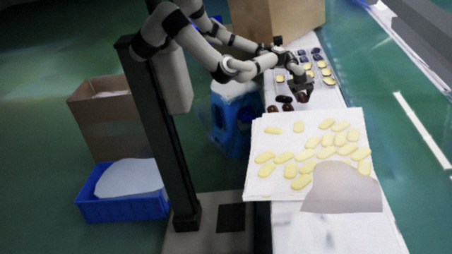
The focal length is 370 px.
Side to side, the width of the plastic sheet at x=360, y=191 is about 0.2m.
A straight line from the blue crate at x=109, y=214 to the yellow insert at x=289, y=171 would be 1.5m long.
Of the clear plastic tray at x=318, y=82 and the yellow insert at x=289, y=171, the more distant from the viewpoint is the clear plastic tray.
